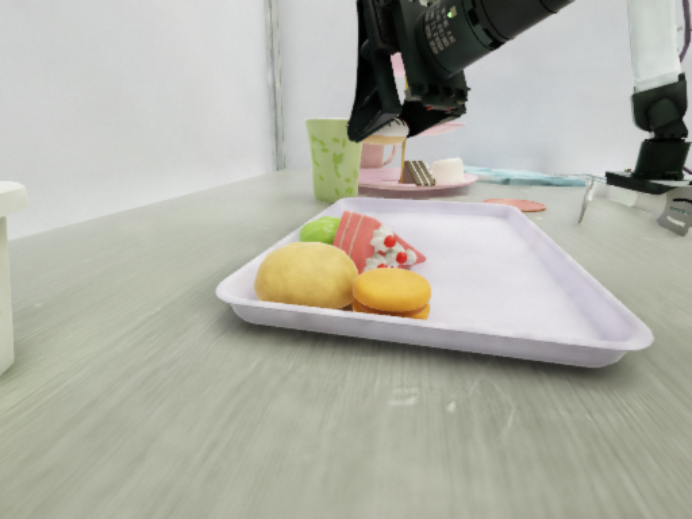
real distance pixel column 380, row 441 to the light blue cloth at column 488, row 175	717 millimeters
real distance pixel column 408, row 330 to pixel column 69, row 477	127 millimeters
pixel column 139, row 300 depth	213 millimeters
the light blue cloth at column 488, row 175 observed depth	735 millimeters
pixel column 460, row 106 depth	363 millimeters
